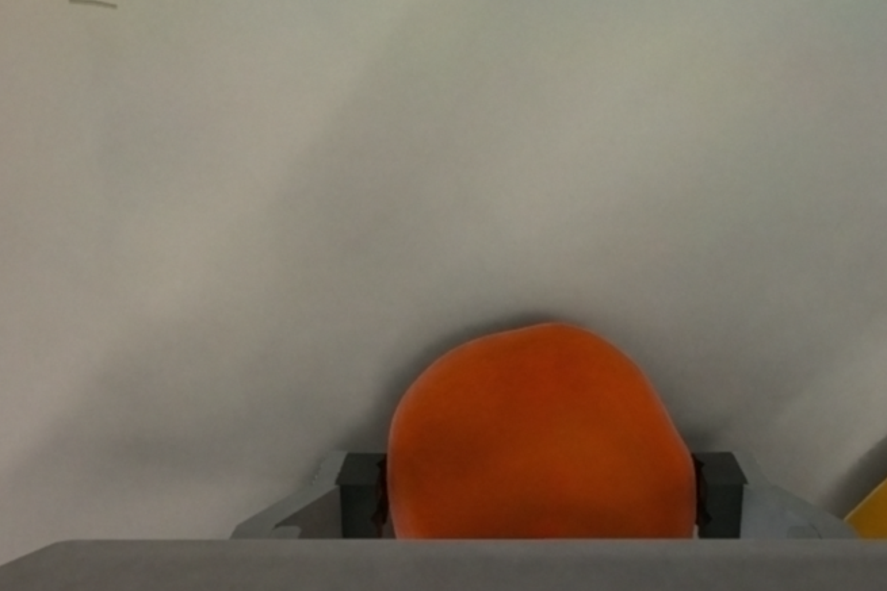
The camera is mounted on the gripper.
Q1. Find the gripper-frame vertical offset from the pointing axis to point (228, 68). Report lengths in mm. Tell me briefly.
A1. Shift 102 mm up.

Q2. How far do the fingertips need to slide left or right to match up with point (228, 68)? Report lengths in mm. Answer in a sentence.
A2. For the fingers to line up with point (228, 68), the hand should shift 76 mm left.

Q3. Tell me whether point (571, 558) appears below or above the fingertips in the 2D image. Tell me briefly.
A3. In the 2D image, point (571, 558) is below the fingertips.

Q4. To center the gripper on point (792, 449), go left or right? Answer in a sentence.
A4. From the hand's current position, point (792, 449) is to the right.

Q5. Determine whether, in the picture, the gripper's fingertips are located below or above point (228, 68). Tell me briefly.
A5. The gripper's fingertips appear below point (228, 68) in the picture.

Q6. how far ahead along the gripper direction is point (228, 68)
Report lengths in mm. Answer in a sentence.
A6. The forward offset of point (228, 68) from the gripper's fingertips along the gripper's pointing direction is 13 mm.

